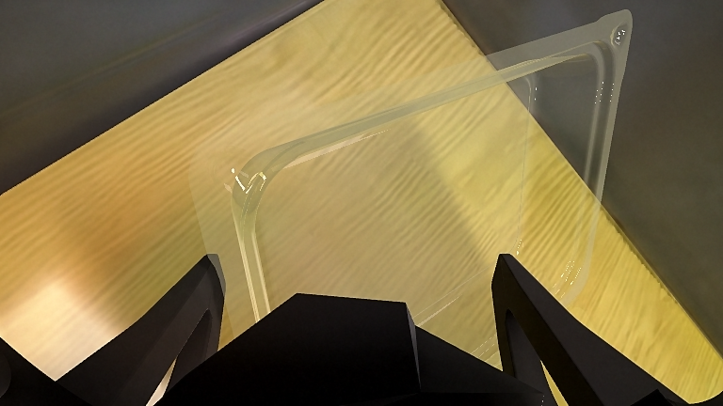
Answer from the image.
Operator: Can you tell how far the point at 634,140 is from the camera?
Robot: I'd estimate 377 mm.
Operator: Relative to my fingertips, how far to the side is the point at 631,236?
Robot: Approximately 236 mm right.
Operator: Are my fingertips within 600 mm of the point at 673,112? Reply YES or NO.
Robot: YES
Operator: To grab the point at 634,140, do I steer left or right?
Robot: Pretty sure it's right.
